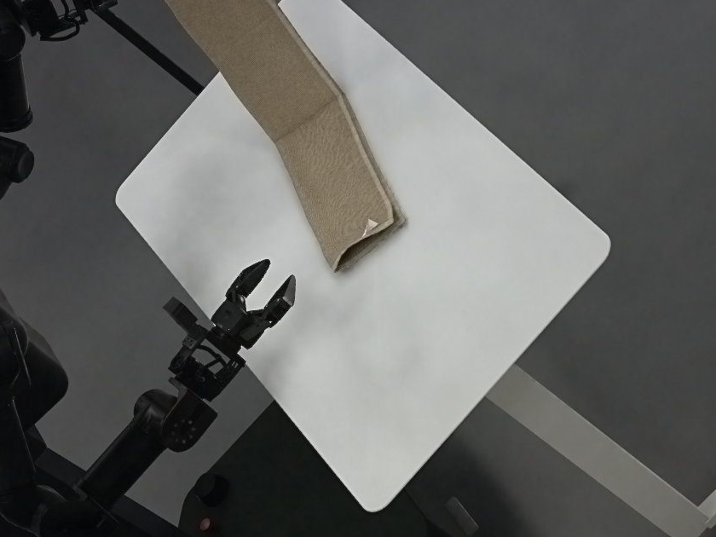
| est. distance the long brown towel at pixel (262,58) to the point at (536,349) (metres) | 0.9 |
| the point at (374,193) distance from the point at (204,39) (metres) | 0.5 |
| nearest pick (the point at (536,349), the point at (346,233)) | point at (346,233) |
